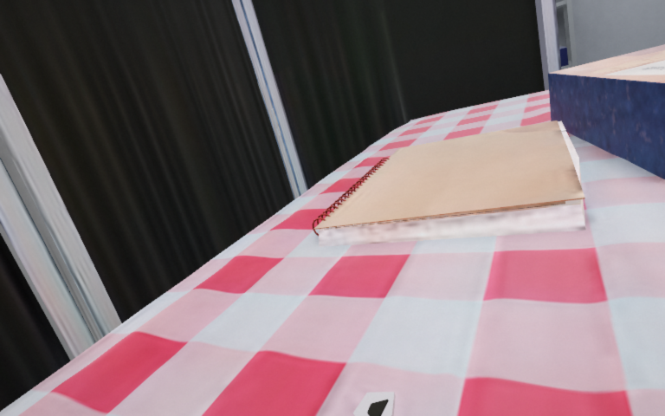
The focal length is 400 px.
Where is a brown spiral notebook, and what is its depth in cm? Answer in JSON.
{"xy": [457, 198], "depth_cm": 22.6}
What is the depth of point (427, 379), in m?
0.12
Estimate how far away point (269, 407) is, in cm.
12.9
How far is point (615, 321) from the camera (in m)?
0.12
